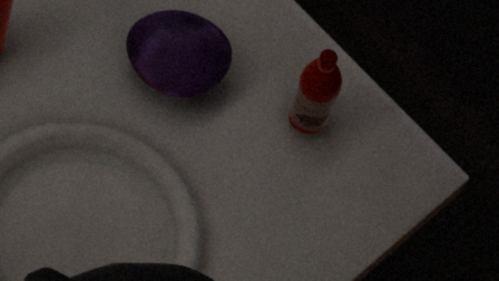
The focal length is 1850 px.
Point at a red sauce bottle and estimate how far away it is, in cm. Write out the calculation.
Pixel: (304, 112)
Endpoints: (297, 83), (336, 99)
Span in the image = sqrt((336 - 297)**2 + (99 - 83)**2) = 42 px
True span ~ 3.1 cm
Distance = focal length * true span / span in the image = 1850 * 3.1 / 42 = 136.5 cm
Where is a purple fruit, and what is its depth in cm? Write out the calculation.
Pixel: (163, 55)
Endpoints: (143, 16), (214, 87)
Span in the image = sqrt((214 - 143)**2 + (87 - 16)**2) = 100 px
True span ~ 7.6 cm
Distance = focal length * true span / span in the image = 1850 * 7.6 / 100 = 140.6 cm
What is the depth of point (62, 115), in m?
1.405
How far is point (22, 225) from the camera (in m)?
1.354
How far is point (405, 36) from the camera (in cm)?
241.7
